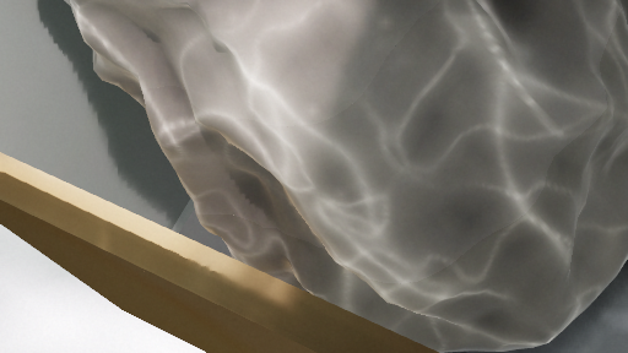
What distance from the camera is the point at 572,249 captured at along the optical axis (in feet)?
1.84

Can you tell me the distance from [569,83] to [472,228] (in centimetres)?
5.4

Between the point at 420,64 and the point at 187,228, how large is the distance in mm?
216

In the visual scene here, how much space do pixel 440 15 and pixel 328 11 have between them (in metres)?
0.04

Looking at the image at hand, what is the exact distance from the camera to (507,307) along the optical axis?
56.9 cm

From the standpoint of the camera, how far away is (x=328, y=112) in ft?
1.64

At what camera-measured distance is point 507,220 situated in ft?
1.77

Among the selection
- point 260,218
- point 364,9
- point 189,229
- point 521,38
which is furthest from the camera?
point 189,229

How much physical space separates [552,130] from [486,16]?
0.153 ft

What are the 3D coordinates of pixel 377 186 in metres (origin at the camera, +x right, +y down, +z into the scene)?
(0.019, 0.003, 0.521)

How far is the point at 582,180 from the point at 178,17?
14.5 cm

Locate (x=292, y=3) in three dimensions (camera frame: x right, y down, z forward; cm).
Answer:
(-0.6, -4.8, 48.5)

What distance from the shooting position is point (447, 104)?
1.715 ft

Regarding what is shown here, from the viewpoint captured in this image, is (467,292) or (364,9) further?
(467,292)

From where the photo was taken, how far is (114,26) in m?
0.52

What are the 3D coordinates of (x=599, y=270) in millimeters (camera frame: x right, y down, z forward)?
(96, 32, 588)

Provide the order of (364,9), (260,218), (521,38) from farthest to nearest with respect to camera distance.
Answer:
(260,218), (521,38), (364,9)

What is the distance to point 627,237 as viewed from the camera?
590 millimetres

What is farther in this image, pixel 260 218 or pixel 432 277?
pixel 260 218

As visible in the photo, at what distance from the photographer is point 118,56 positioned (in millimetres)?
535

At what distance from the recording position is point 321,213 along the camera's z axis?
1.746 ft

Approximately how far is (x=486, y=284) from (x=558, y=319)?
3.7 cm

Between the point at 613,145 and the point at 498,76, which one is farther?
the point at 613,145
